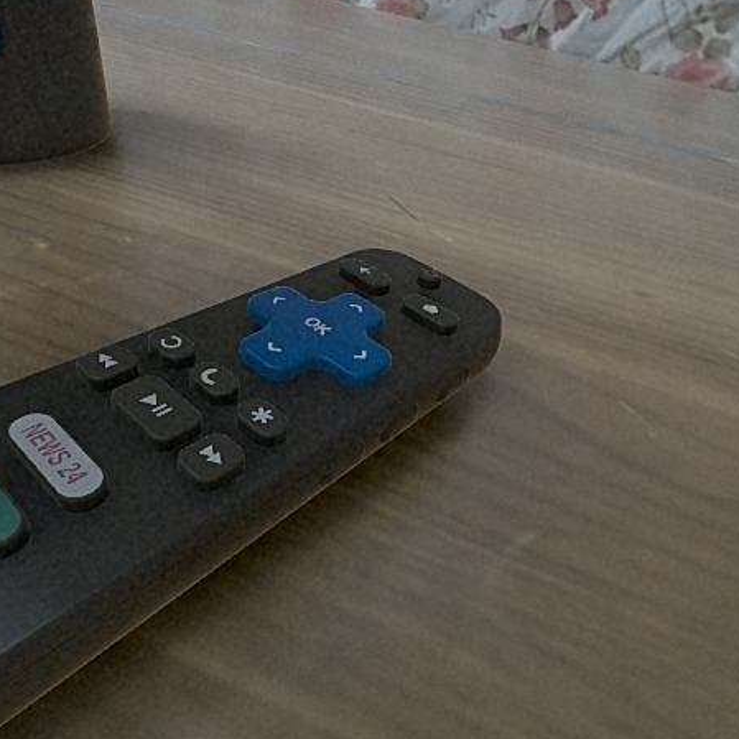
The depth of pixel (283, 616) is 77mm.
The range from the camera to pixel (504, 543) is 95mm.
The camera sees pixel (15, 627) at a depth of 52mm.
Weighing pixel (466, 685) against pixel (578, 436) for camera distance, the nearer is pixel (466, 685).
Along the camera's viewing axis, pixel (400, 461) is 106mm out.
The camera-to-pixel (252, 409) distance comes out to 79mm.
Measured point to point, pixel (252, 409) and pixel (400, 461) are 38mm apart.
